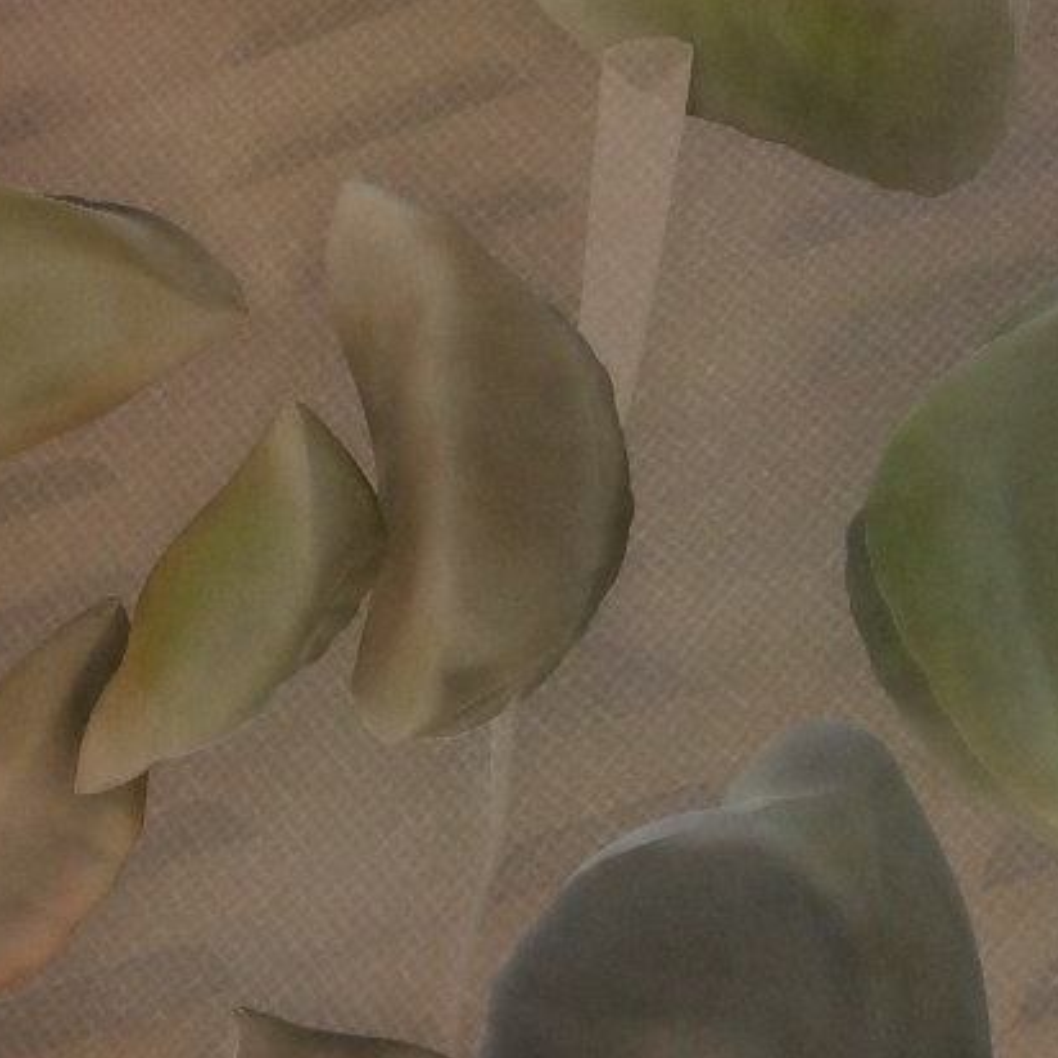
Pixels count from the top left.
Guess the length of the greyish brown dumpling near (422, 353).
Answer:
48 millimeters
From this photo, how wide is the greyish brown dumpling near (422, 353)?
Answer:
25 millimeters
